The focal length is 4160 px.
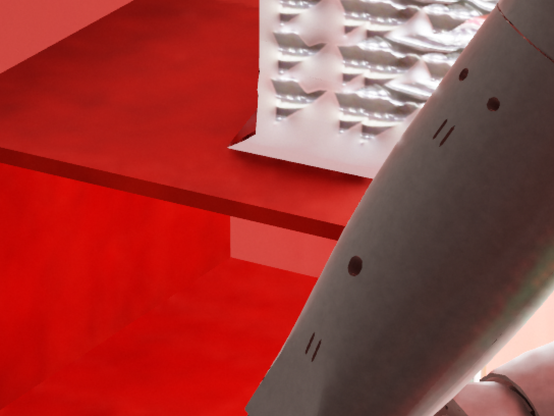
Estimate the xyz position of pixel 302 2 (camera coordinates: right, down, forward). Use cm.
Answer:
(1.6, -12.9, 260.9)

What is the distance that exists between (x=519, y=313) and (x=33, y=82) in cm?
71.3

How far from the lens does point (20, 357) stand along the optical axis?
2876 millimetres

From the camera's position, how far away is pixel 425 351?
2.160 meters

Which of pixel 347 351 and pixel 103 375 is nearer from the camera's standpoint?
pixel 347 351

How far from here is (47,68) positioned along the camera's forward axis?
2827 millimetres

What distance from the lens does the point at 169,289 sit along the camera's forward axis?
119.56 inches

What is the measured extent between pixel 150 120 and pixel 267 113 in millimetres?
125

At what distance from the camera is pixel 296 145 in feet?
8.652

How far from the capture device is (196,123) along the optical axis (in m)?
2.733

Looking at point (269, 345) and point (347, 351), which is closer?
point (347, 351)

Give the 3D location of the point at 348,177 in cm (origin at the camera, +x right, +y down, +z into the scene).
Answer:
(4.6, -1.9, 264.7)

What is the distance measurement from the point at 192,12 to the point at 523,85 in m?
0.828

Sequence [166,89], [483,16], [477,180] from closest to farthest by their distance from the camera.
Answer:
[477,180]
[483,16]
[166,89]

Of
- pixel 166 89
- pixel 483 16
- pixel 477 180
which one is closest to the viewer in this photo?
pixel 477 180

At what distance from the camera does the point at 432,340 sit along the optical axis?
2157mm

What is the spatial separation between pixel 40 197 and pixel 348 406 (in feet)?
2.363

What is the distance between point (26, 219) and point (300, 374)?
68.5cm

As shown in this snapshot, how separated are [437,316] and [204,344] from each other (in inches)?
32.50

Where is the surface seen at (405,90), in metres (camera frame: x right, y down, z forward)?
(0.080, -0.073, 2.591)

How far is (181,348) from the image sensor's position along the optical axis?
2.958m

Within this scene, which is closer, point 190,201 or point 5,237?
point 190,201

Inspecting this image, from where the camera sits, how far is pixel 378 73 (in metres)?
2.598
